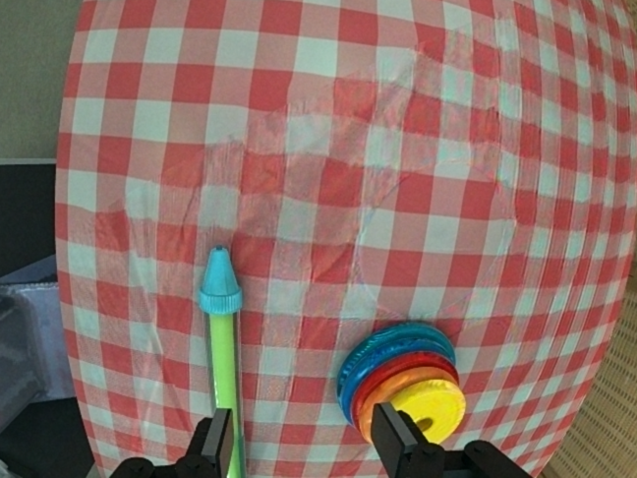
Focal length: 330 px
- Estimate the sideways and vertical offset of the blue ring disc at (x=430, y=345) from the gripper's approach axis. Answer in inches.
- 4.5 inches to the right and 0.5 inches down
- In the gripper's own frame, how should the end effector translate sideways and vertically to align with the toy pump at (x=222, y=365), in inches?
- 2.1 inches to the left and 0.8 inches down
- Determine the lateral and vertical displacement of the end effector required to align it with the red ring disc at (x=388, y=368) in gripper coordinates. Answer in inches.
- 2.9 inches to the right and 0.9 inches down
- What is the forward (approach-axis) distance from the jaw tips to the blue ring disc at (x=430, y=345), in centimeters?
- 10.9 centimeters
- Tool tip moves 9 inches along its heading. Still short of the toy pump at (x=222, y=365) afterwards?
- No
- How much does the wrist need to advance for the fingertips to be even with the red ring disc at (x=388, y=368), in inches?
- 3.8 inches
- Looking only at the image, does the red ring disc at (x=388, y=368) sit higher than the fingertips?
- Yes
